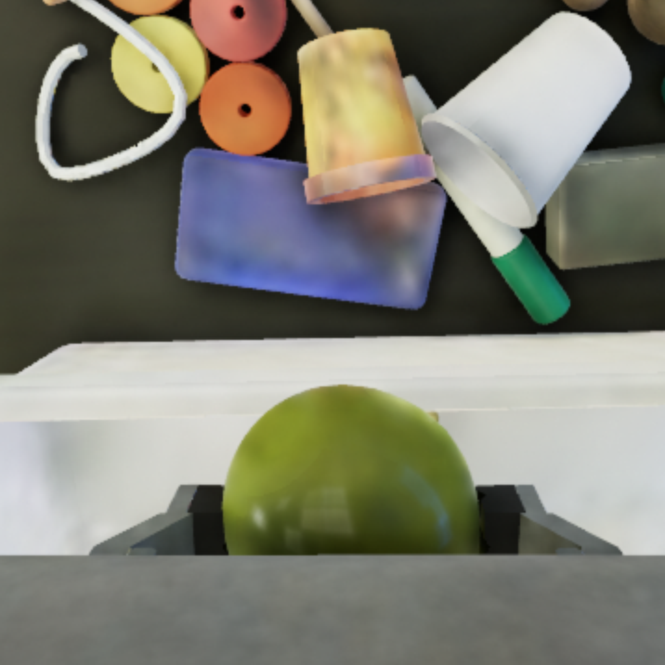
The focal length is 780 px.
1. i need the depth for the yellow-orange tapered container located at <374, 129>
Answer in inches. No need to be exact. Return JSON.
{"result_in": 10}
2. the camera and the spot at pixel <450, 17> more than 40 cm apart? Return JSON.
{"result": false}
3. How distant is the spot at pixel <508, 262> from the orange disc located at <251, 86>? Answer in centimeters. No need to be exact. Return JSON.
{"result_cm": 13}
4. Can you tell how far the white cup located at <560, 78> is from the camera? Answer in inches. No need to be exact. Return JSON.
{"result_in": 10}
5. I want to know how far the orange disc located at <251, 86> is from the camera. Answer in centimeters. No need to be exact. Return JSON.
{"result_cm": 30}
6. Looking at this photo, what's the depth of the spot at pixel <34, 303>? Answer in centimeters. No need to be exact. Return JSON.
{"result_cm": 35}
